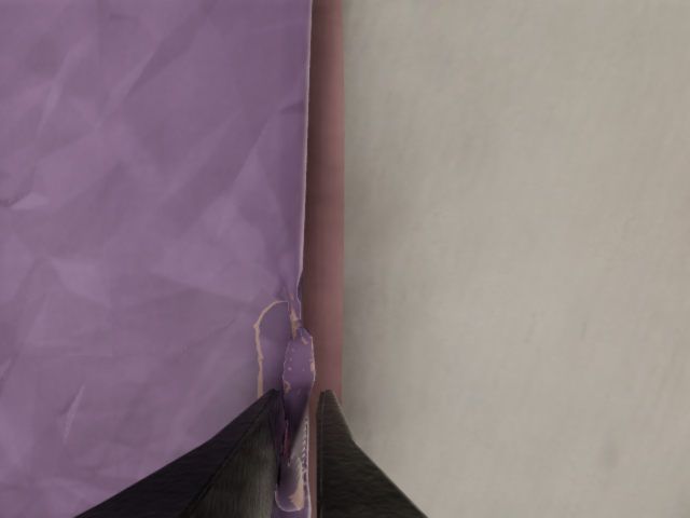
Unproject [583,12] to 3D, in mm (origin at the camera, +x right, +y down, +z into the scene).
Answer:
(68, -71, 141)

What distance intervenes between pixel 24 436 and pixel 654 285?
0.625 feet

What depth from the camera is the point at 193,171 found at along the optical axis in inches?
4.98

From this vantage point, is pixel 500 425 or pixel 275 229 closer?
pixel 275 229

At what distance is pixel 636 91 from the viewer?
142 millimetres

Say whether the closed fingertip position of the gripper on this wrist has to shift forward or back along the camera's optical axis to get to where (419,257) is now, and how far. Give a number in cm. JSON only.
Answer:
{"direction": "forward", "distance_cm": 3.3}

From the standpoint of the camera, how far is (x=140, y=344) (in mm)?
133

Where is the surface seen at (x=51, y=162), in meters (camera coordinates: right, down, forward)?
(-0.081, -0.027, 0.135)

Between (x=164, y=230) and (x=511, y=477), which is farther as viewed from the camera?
(x=511, y=477)

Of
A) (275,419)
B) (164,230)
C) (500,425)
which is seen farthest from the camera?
(500,425)

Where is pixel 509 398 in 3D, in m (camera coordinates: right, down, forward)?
(0.050, 0.043, 0.151)

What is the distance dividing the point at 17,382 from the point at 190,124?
8.9 centimetres

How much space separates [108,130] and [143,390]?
71 mm

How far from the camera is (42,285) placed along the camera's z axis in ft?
0.453

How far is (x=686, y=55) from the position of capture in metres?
0.141

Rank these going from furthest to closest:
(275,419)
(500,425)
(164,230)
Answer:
(500,425) → (164,230) → (275,419)

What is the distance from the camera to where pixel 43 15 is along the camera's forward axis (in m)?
0.133

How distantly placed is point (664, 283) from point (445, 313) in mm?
66

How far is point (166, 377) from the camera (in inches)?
5.19

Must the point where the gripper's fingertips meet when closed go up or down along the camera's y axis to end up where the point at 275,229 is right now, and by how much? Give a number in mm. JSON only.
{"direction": "up", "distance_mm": 36}

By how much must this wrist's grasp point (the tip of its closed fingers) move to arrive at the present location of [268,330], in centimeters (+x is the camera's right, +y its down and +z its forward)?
(-0.8, -1.0, 1.1)

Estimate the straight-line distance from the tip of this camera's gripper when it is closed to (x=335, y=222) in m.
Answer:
0.051

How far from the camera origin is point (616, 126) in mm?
143

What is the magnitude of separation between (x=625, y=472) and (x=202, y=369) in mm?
132

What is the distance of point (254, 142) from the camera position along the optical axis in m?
0.123

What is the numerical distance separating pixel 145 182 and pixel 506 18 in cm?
11.1
